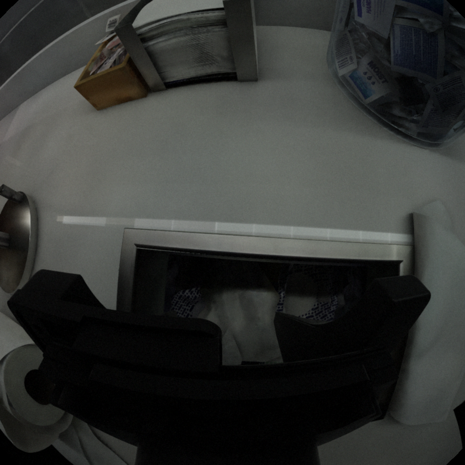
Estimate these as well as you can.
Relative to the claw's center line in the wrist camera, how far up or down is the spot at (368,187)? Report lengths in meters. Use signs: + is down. -0.083
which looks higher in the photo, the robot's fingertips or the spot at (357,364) the robot's fingertips
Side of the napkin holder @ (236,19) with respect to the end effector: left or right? right
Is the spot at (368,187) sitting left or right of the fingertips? right
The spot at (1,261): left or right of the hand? left
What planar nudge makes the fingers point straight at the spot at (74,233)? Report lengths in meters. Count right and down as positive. (-0.183, -0.027)
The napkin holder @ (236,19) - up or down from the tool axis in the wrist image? up
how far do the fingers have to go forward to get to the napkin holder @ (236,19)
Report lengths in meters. 0.102
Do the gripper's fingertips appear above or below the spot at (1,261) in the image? below
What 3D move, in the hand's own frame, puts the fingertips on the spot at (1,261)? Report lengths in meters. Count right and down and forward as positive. (-0.380, 0.015, 0.066)
